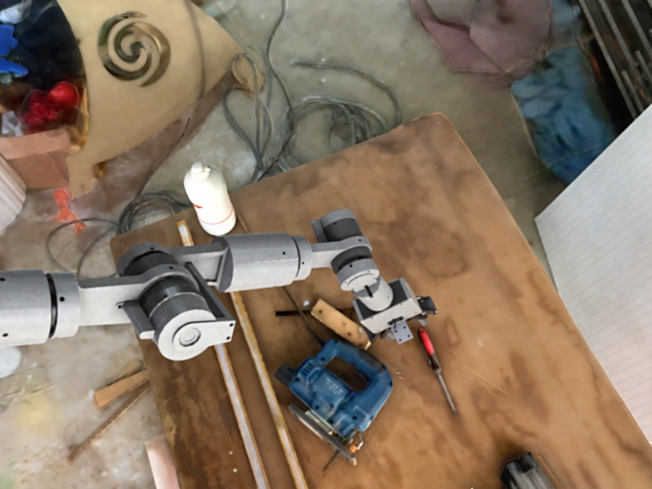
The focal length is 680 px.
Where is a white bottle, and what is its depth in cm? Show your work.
Location: (208, 212)
Endpoints: (194, 205), (227, 194)
Apparent size = √((227 − 194)² + (205 − 194)²) = 35 px
Physical size ≈ 7.3 cm
Depth = focal length × physical size / apparent size = 680 × 7.3 / 35 = 141.8 cm
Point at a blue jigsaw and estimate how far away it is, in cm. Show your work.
Location: (342, 414)
Endpoints: (277, 379), (370, 424)
Apparent size = √((370 − 277)² + (424 − 379)²) = 103 px
Physical size ≈ 20.0 cm
Depth = focal length × physical size / apparent size = 680 × 20.0 / 103 = 132.0 cm
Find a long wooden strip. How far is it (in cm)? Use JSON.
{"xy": [255, 352], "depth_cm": 134.5}
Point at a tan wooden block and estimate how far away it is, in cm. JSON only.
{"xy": [361, 337], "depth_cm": 136.2}
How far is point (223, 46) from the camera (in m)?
2.693
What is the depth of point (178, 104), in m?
2.582
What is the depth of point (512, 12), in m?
2.789
